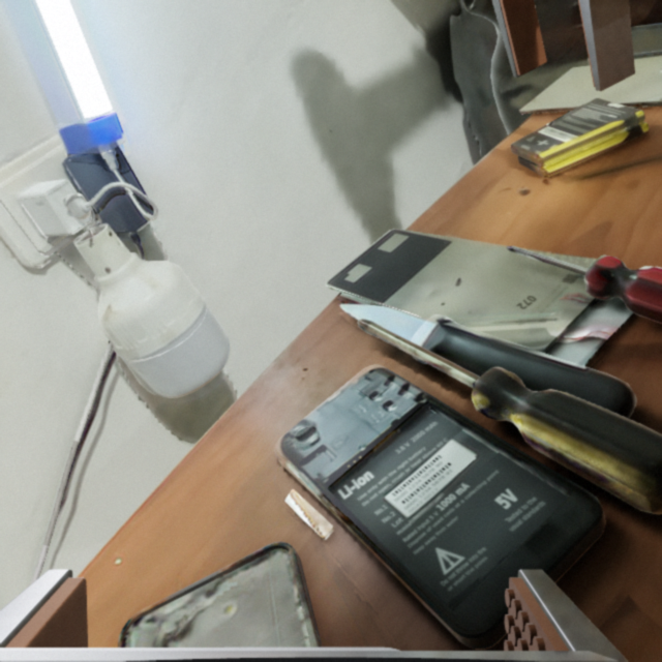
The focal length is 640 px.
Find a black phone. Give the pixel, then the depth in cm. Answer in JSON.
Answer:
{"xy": [416, 515], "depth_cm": 21.7}

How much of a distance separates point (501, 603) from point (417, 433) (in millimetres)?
82

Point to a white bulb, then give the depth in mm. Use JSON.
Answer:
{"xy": [134, 309], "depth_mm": 418}

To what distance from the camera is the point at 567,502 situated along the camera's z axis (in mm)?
193

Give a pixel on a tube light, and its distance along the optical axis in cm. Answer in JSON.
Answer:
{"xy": [35, 19], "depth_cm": 38.7}

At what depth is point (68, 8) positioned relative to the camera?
1.272 ft

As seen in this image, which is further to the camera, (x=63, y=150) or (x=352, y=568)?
(x=63, y=150)

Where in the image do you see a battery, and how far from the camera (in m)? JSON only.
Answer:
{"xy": [546, 144], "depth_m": 0.390}

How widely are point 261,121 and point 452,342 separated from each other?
16.26 inches

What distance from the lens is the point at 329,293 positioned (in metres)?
0.695

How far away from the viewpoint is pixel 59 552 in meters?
0.475

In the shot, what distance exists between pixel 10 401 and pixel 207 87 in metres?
0.308

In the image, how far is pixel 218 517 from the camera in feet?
0.860

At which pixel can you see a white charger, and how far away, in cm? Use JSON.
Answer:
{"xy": [62, 198], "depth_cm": 41.1}

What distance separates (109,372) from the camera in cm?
49.8

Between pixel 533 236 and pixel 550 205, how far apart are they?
1.24 inches

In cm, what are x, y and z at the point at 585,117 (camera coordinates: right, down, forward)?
(15.9, -13.3, 39.8)

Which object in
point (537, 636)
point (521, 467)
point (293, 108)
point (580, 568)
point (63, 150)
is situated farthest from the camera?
point (293, 108)

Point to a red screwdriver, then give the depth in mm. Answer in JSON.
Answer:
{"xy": [609, 284], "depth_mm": 257}

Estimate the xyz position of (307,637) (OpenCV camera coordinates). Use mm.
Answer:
(-7, 93, 195)

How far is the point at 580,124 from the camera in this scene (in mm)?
393

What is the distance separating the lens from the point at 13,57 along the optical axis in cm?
43.5

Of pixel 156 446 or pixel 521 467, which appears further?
pixel 156 446
